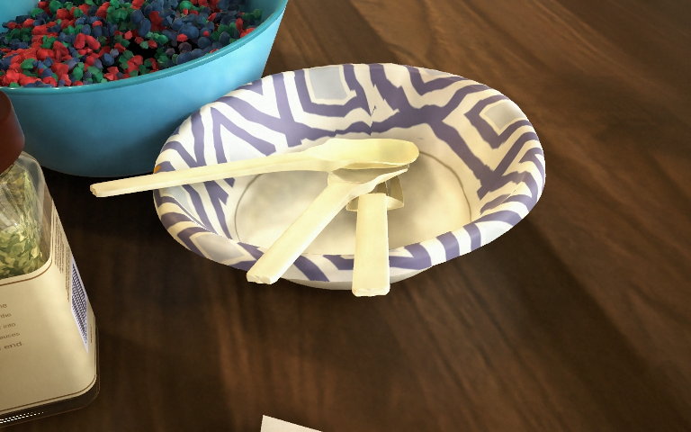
further back: the spot at (570,184) or the plastic spoon @ (303,229) = spot at (570,184)
estimated depth of the plastic utensil @ (371,265) (inches) = 9.6
range to the spot at (629,335) (inches) = 11.2
farther item, the spot at (121,15) vs the spot at (637,220) = spot at (121,15)
the spot at (212,38) / the plastic utensil @ (371,265) distance (inches) = 8.2
distance camera to the spot at (212,38) (inches) = 16.0
farther object (the spot at (616,83) | the spot at (261,386)) = spot at (616,83)
d(the spot at (261,386), the plastic spoon @ (303,229)) (inches) = 2.2
